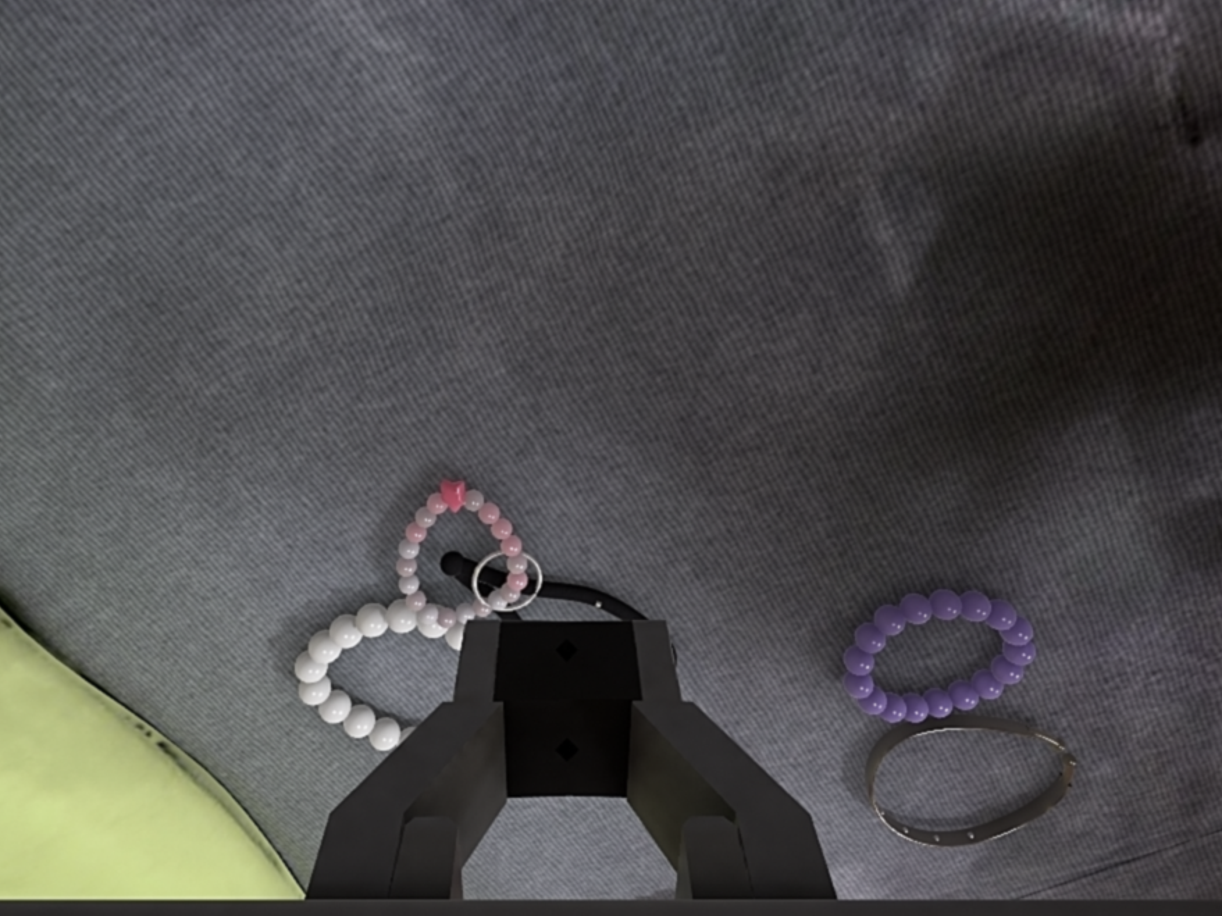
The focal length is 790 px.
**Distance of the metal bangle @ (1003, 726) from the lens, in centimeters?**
Approximately 27.7cm.

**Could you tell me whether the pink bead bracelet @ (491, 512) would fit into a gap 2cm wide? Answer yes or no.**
No.

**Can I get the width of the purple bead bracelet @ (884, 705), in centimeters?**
Approximately 5.9cm.

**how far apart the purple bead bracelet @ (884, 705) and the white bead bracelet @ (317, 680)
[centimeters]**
Approximately 19.3cm.

